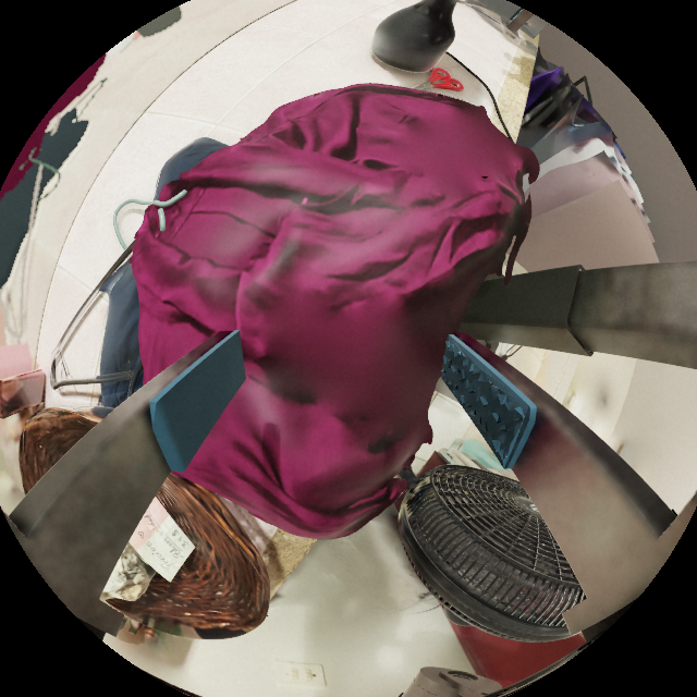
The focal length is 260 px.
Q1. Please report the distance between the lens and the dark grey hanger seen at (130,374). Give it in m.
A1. 0.18 m

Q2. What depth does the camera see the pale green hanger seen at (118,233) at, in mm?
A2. 205 mm

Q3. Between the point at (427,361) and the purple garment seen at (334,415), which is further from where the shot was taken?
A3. the point at (427,361)

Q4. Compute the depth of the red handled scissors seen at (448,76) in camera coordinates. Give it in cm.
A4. 24 cm

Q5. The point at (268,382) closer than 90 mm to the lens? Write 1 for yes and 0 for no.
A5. 0

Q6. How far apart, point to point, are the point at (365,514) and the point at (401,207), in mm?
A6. 332 mm

